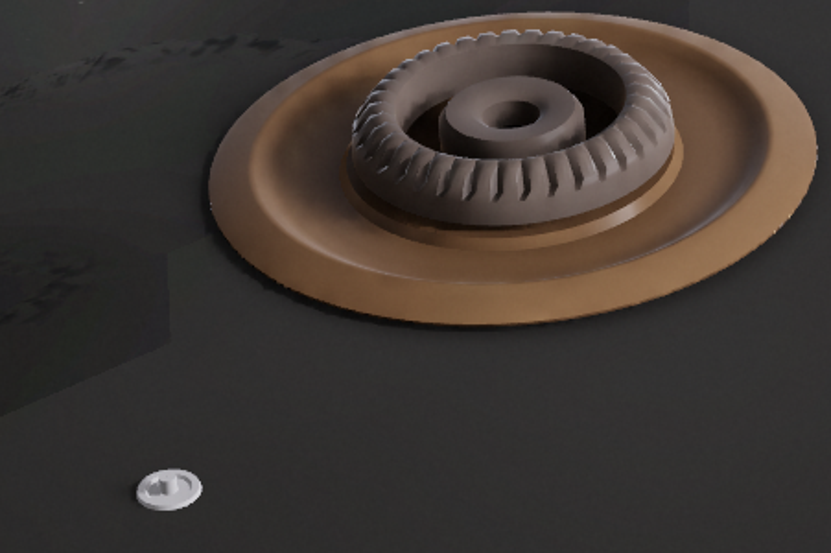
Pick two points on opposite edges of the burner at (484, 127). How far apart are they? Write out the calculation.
Real size ≈ 11.8 cm
Opposite edges: (353, 127), (673, 127)
Size in pixels = 673 − 353 = 320 px
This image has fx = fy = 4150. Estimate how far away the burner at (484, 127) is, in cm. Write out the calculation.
Depth = focal length × real size ÷ size in pixels = 4150 × 11.8 ÷ 320 = 153.0 cm
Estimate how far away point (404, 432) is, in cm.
139.8
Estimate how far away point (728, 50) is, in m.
1.591
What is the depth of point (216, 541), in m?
1.355
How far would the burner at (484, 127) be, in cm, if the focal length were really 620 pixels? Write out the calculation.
Depth = focal length × real size ÷ size in pixels = 620 × 11.8 ÷ 320 = 22.9 cm
